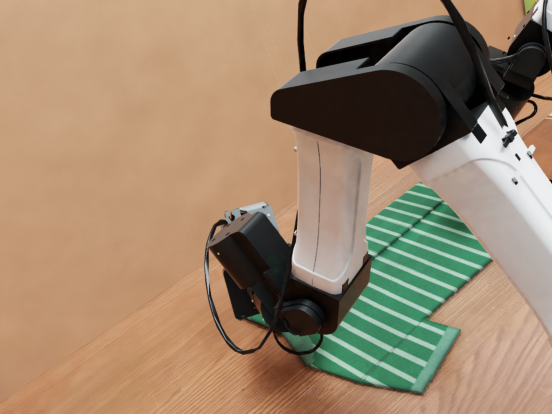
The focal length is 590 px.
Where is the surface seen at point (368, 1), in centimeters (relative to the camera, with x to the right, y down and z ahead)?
(18.3, -40.5, 115.8)

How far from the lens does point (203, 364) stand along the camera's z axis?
837 millimetres

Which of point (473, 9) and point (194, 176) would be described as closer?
point (194, 176)

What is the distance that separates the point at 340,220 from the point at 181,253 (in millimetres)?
617

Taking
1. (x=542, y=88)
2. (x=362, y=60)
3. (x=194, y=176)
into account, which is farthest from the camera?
(x=542, y=88)

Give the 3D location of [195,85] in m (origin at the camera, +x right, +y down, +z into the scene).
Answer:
(-0.136, -0.206, 0.996)

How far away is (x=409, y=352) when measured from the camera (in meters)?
0.713

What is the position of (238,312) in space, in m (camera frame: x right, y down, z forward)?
(-0.045, 0.128, 0.710)

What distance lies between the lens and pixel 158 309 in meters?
1.002

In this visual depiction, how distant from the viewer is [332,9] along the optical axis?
111.6 centimetres

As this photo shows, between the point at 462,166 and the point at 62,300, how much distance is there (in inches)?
30.00

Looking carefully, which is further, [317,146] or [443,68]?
[317,146]

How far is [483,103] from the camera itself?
1.280 ft

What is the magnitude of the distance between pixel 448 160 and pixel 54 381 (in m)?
0.784

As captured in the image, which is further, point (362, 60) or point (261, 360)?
point (261, 360)

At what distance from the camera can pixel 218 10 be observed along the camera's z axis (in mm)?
989

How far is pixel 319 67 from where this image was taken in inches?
17.90

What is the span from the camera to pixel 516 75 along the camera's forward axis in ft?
2.402

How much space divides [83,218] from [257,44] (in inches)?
16.77

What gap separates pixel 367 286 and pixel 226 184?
351 millimetres

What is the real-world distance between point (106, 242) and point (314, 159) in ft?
1.999

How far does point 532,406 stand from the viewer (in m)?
0.599

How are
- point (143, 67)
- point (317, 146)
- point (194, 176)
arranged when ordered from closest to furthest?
point (317, 146) < point (143, 67) < point (194, 176)
